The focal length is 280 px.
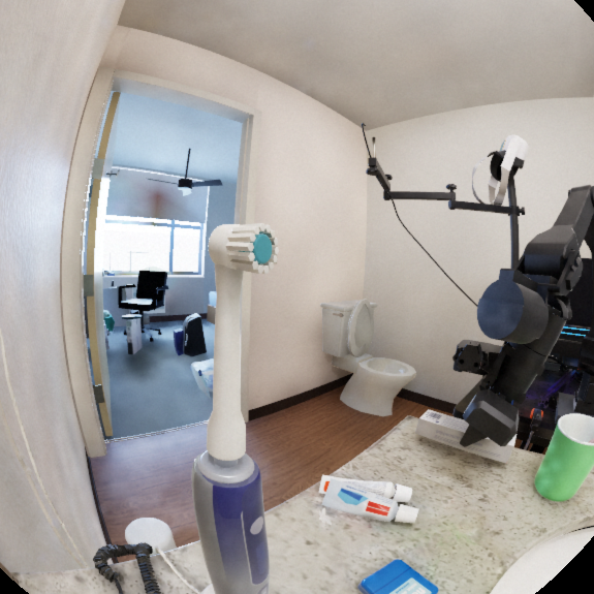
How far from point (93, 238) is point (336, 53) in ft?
5.83

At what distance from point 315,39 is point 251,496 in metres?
1.88

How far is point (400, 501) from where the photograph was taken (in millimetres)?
224

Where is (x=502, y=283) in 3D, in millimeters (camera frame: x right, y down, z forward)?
(195, -9, 214)

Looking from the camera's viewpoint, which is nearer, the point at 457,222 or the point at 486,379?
the point at 486,379

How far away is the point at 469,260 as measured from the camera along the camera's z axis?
1.77 metres

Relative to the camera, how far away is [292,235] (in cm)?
184.9

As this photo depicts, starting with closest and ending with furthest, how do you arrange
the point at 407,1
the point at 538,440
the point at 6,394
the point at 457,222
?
the point at 6,394 < the point at 538,440 < the point at 407,1 < the point at 457,222

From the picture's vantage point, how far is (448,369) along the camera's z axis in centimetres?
191.6

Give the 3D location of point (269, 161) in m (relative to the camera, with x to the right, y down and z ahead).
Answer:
(-0.173, -0.867, 1.634)

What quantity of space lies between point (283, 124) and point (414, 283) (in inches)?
61.93

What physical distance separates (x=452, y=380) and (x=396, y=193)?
1743mm

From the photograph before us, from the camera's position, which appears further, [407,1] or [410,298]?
[410,298]

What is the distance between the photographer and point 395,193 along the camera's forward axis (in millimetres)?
769

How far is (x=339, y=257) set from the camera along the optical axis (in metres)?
2.21

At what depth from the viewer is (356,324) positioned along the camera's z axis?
205.6 centimetres

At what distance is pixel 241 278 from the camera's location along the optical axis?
0.08 metres

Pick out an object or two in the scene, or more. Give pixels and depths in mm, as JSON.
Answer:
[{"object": "green mug", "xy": [564, 418], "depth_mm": 204}, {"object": "blue floss container", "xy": [401, 570], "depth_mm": 132}, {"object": "squeezed tube", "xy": [352, 500], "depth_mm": 226}, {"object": "long toothpaste box", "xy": [430, 428], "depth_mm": 329}, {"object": "electric toothbrush", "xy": [237, 529], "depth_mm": 76}]
